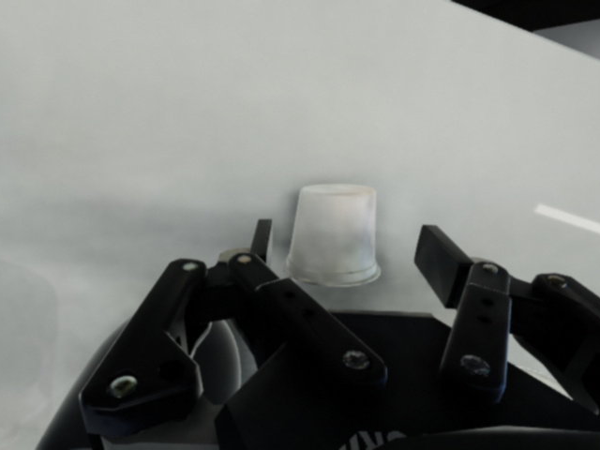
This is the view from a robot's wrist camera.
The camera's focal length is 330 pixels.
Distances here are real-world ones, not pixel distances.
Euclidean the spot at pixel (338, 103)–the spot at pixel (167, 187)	11 cm.
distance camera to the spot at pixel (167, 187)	19 cm.
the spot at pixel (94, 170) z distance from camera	18 cm.
